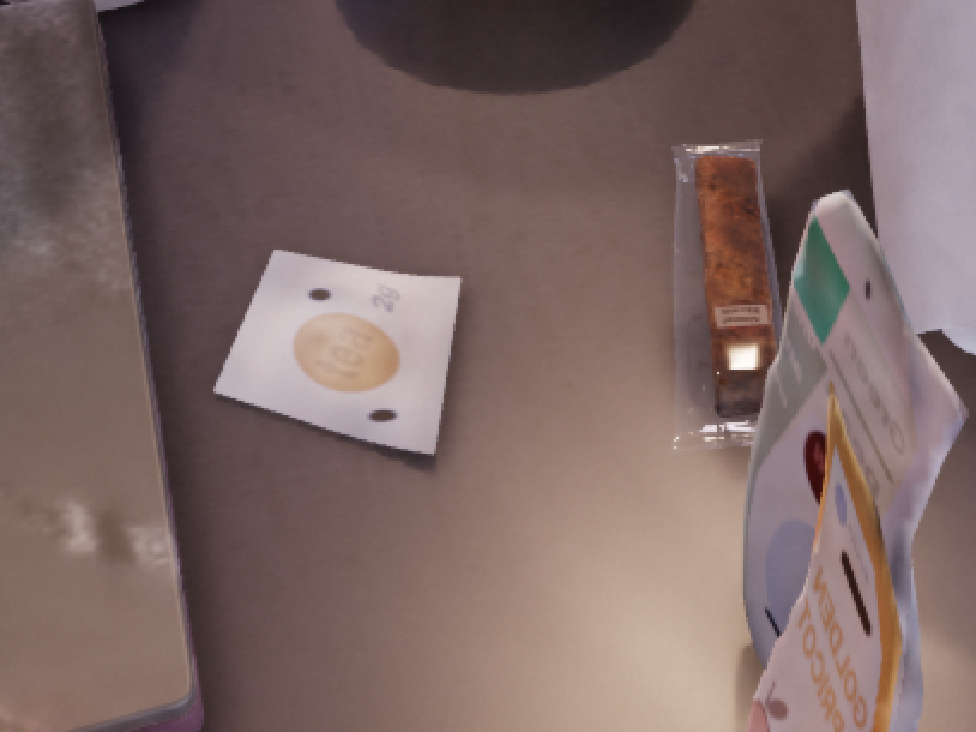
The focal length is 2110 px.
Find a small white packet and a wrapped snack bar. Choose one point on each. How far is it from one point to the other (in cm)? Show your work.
Small white packet: pixel (312, 337), depth ≈ 83.1 cm
Wrapped snack bar: pixel (720, 183), depth ≈ 86.7 cm
Difference across the image ≈ 17.2 cm
Depth difference = 86.7 − 83.1 = 3.6 cm
Straight-line distance = √(difference across the image² + depth difference²) = √(17.2² + 3.6²) = 17.6 cm
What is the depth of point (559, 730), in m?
0.711
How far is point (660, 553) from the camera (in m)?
0.762
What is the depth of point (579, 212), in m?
0.886
